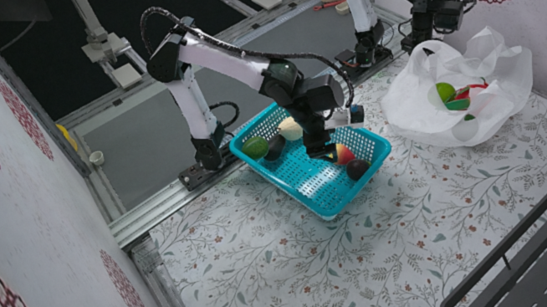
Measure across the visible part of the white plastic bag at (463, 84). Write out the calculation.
Real size ≈ 30.5 cm
Edge pixels: (427, 143), (497, 31)
Apparent size = √((497 − 427)² + (143 − 31)²) = 132 px
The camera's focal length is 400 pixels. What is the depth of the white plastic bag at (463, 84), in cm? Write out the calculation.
Distance = focal length × real size ÷ apparent size = 400 × 30.5 ÷ 132 = 92.4 cm
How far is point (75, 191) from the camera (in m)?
0.931
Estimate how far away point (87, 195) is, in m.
1.079
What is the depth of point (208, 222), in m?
1.032
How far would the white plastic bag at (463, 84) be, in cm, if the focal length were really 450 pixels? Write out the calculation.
Distance = focal length × real size ÷ apparent size = 450 × 30.5 ÷ 132 = 104.0 cm
